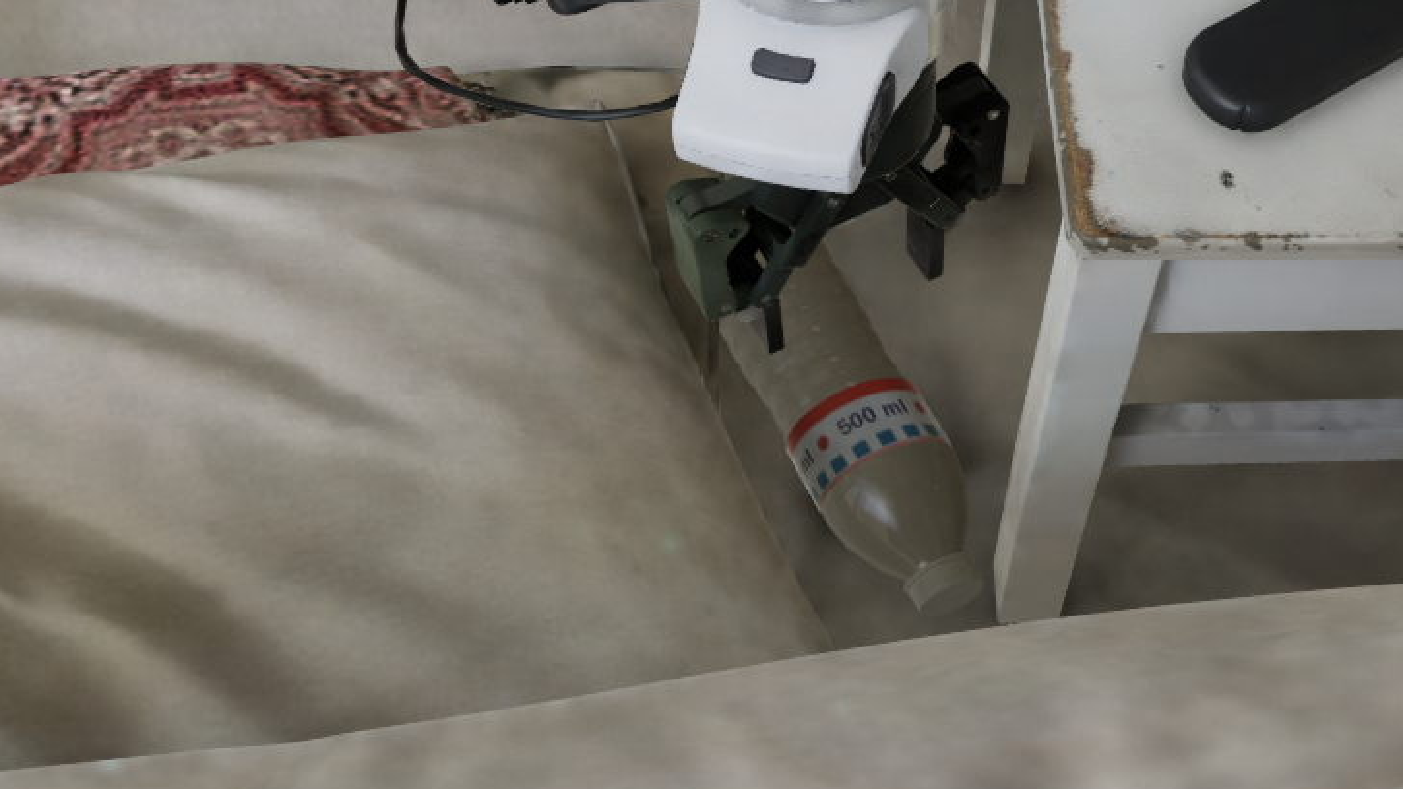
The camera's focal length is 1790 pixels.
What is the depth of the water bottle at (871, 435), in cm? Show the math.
Actual size ≈ 6.1 cm
Edge pixels: (802, 478), (924, 403)
Size in the image = √((924 − 802)² + (478 − 403)²) = 143 px
Distance from the camera = focal length × actual size / size in the image = 1790 × 6.1 / 143 = 76.4 cm
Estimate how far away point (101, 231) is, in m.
0.602
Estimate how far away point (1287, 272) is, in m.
0.556
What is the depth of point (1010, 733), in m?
0.365
